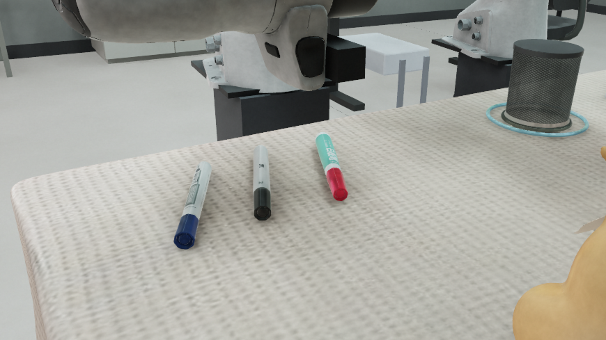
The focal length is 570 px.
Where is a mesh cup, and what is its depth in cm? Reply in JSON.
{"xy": [539, 101], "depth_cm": 69.7}
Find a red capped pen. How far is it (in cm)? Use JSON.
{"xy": [326, 156], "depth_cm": 57.6}
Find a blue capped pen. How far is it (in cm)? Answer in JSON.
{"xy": [197, 180], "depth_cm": 51.8}
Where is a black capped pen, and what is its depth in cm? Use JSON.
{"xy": [260, 168], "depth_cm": 54.5}
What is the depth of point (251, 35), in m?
0.800
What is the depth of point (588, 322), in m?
0.278
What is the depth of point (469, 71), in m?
1.118
